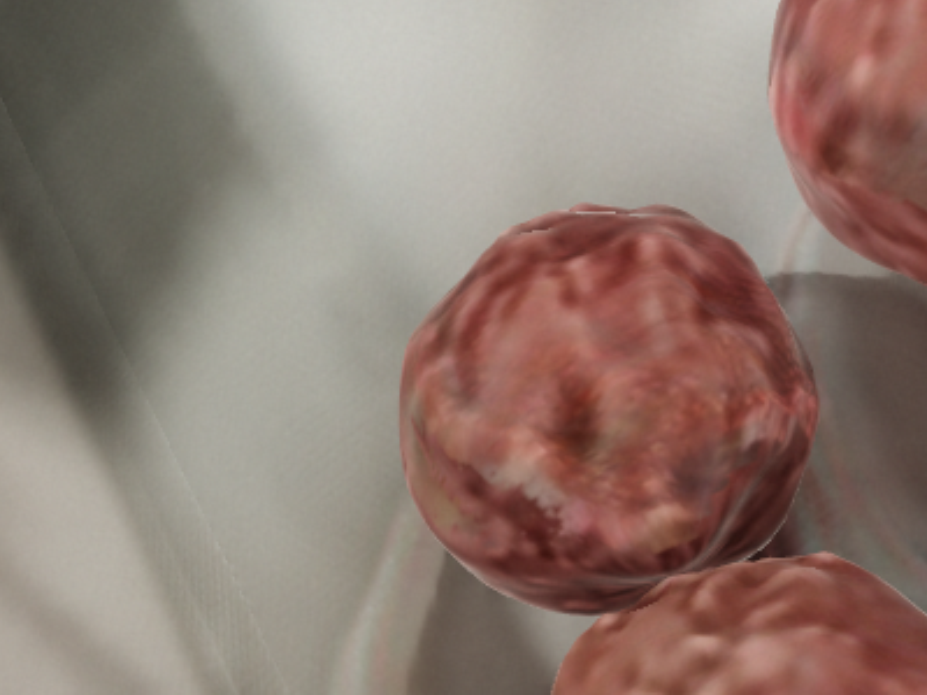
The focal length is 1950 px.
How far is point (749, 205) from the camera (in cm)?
33.2
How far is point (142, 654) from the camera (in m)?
0.341
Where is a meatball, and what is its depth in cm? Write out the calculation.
Position in the image: (609, 424)
Endpoints: (407, 483), (792, 326)
Apparent size = √((792 − 407)² + (483 − 326)²) = 416 px
Physical size ≈ 6.1 cm
Distance from the camera = focal length × physical size / apparent size = 1950 × 6.1 / 416 = 28.6 cm
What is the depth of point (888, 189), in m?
0.263
